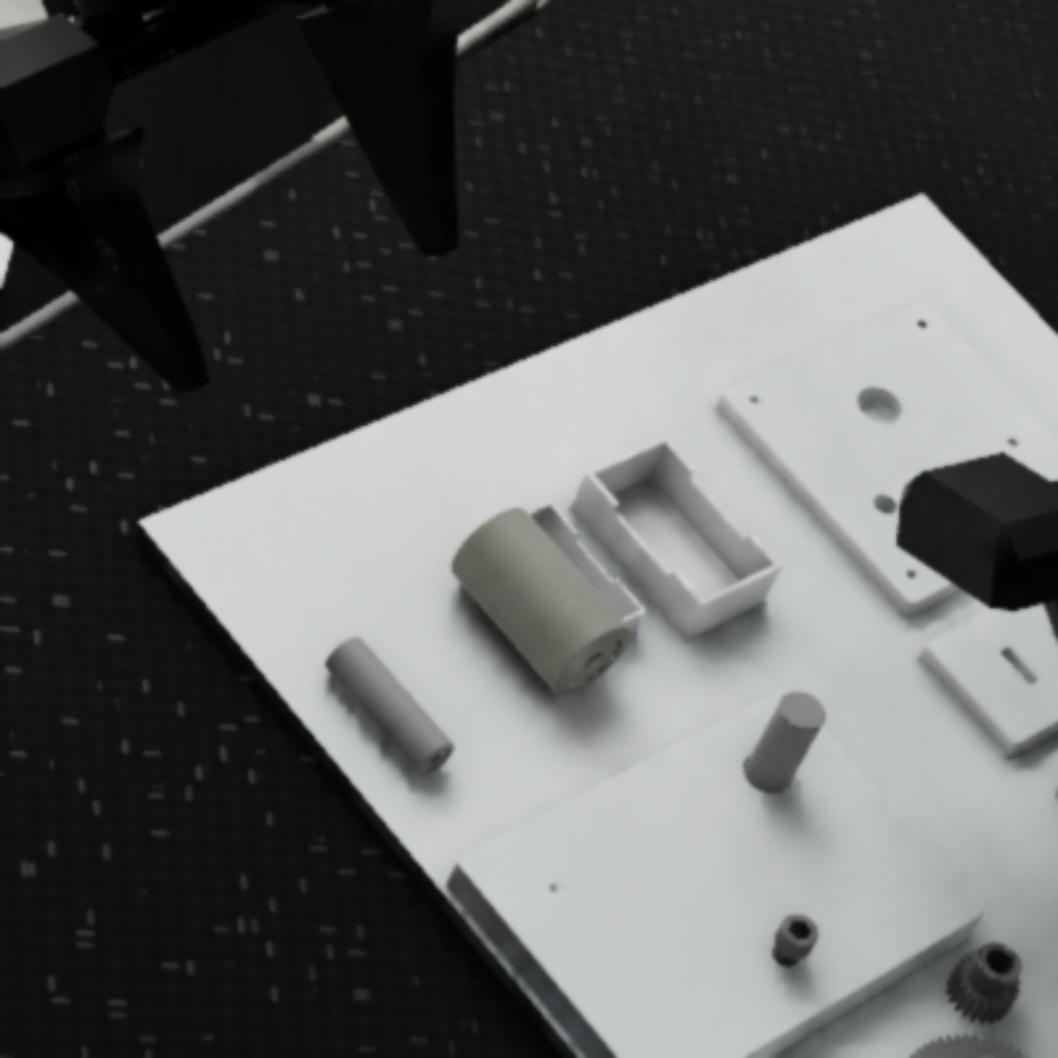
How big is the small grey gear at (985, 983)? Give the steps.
Actual size ≈ 2.8 cm
Edges: (963, 1017), (1010, 946)
Size in pixels = √((1010 - 963)² + (1017 - 946)²) = 85 px
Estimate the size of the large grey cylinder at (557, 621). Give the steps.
Actual size ≈ 6.5 cm
Edges: (477, 529), (604, 674)
Size in pixels = √((604 - 477)² + (674 - 529)²) = 193 px
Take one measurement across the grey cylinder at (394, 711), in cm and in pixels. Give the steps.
Actual size ≈ 5.2 cm
Edges: (338, 647), (441, 765)
Size in pixels = √((441 - 338)² + (765 - 647)²) = 157 px
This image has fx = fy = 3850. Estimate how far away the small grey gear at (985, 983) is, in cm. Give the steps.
Depth = focal length · actual size / size in pixels = 3850 · 2.8 / 85 = 126.8 cm
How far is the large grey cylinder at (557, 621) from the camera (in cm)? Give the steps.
Depth = focal length · actual size / size in pixels = 3850 · 6.5 / 193 = 129.7 cm
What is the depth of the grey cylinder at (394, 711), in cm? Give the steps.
Depth = focal length · actual size / size in pixels = 3850 · 5.2 / 157 = 127.5 cm
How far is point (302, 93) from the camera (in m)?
1.656
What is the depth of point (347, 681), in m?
1.261
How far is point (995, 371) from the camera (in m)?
1.476
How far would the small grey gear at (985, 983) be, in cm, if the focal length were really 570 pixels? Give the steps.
Depth = focal length · actual size / size in pixels = 570 · 2.8 / 85 = 18.8 cm
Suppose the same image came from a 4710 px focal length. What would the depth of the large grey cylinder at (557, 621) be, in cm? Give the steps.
Depth = focal length · actual size / size in pixels = 4710 · 6.5 / 193 = 158.6 cm
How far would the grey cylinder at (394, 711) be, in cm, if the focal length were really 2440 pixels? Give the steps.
Depth = focal length · actual size / size in pixels = 2440 · 5.2 / 157 = 80.8 cm
